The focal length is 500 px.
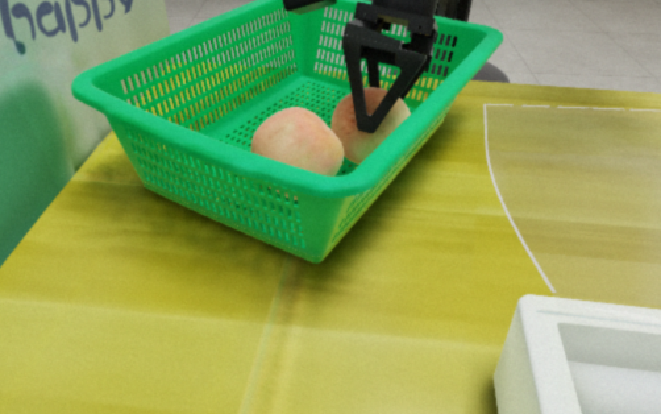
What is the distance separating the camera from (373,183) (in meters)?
0.31

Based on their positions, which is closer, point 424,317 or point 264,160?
point 264,160

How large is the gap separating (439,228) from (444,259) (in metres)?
0.04

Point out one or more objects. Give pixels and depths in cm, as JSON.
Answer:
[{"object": "green plastic basket", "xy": [319, 215], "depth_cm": 34.9}]

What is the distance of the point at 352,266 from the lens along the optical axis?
0.41m

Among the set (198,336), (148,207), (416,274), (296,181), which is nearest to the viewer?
(296,181)

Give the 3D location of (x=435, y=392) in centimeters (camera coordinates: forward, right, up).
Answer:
(32.4, 6.6, -11.6)

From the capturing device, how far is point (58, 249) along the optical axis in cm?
41.0

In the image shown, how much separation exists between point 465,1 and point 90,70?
647mm

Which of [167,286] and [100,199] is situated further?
[100,199]

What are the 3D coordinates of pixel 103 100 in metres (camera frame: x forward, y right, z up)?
(0.374, -0.170, 0.080)

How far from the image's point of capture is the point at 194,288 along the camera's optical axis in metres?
0.38

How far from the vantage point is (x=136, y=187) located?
474mm

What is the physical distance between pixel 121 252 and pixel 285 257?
13.2 cm

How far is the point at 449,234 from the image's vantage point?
437 millimetres

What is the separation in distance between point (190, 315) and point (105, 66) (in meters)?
0.22

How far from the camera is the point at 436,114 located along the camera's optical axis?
1.253ft

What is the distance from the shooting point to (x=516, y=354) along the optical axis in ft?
0.92
